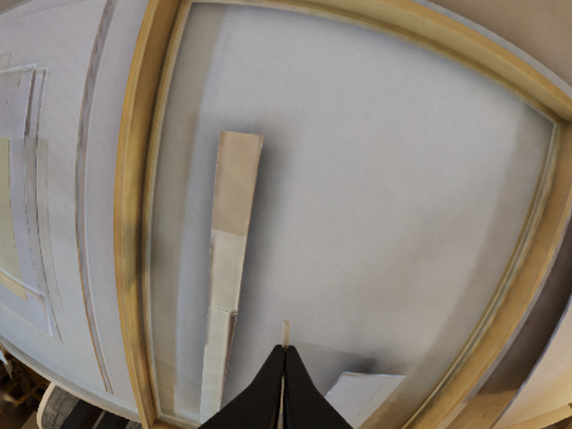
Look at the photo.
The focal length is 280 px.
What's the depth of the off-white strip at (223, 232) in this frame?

0.110 metres.

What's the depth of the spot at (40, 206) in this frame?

0.121 metres.

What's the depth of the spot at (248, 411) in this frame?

0.051 metres.

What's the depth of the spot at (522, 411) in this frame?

0.125 metres.

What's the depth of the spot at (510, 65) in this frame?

0.075 metres.

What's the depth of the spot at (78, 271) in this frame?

0.131 metres.

